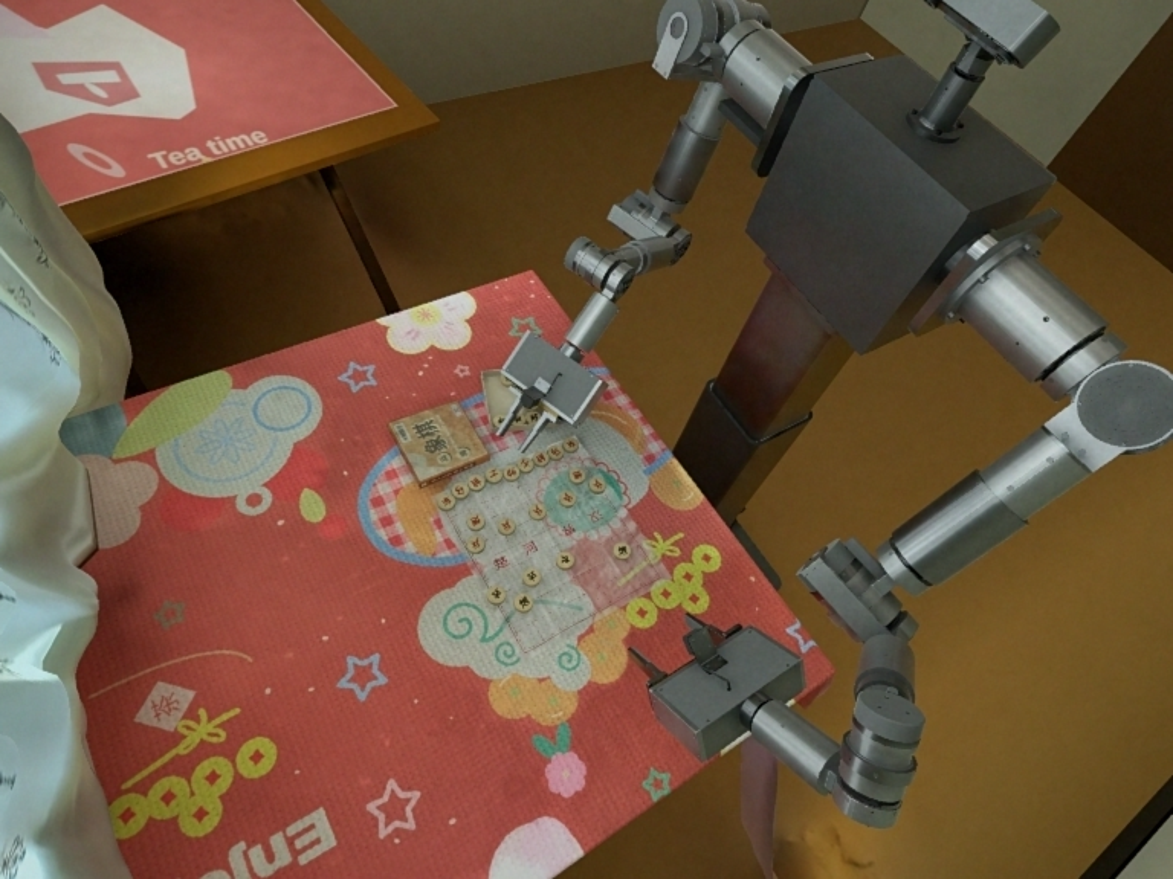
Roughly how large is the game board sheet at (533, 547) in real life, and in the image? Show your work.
Actual size: about 26.9 cm
Edge pixels: (476, 580), (619, 499)
Size in the image = sqrt((619 - 476)^2 + (580 - 499)^2) = 164 px
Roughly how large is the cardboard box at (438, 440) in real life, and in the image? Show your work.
Actual size: about 12.4 cm
Edge pixels: (403, 456), (473, 426)
Size in the image = sqrt((473 - 403)^2 + (456 - 426)^2) = 76 px
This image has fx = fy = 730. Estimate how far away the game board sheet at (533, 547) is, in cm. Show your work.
Distance from the camera = focal length * actual size / size in the image = 730 * 26.9 / 164 = 119.7 cm
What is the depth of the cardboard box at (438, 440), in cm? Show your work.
Distance from the camera = focal length * actual size / size in the image = 730 * 12.4 / 76 = 119.1 cm
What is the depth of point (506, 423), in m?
1.166
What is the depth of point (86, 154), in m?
1.407
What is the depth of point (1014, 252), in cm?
84.7
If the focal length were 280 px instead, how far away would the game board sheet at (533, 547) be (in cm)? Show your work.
Distance from the camera = focal length * actual size / size in the image = 280 * 26.9 / 164 = 45.9 cm
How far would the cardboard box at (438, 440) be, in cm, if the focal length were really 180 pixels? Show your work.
Distance from the camera = focal length * actual size / size in the image = 180 * 12.4 / 76 = 29.4 cm
